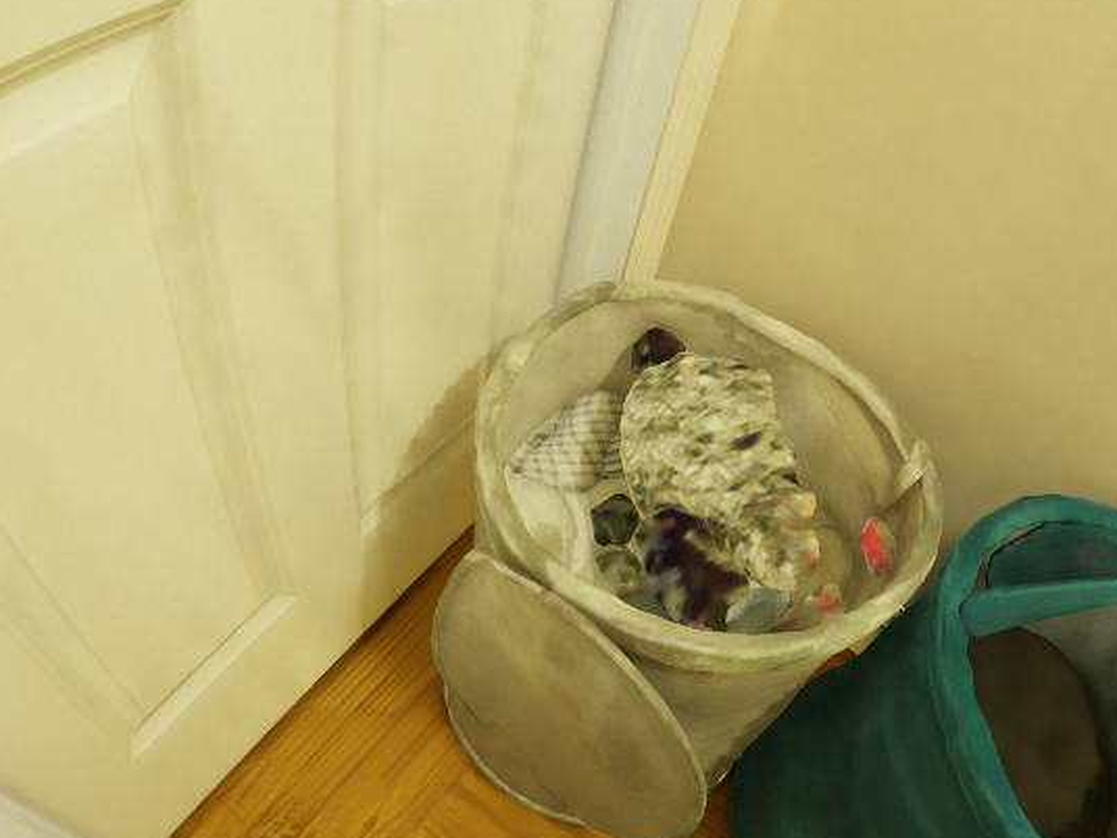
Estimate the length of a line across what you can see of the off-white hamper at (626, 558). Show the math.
True span: about 61.7 cm
Edges: (460, 738), (824, 346)
Span in the image = sqrt((824 - 460)^2 + (738 - 346)^2) = 535 px
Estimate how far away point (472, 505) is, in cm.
109.2
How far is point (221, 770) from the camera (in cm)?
83.4
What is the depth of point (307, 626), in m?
0.84
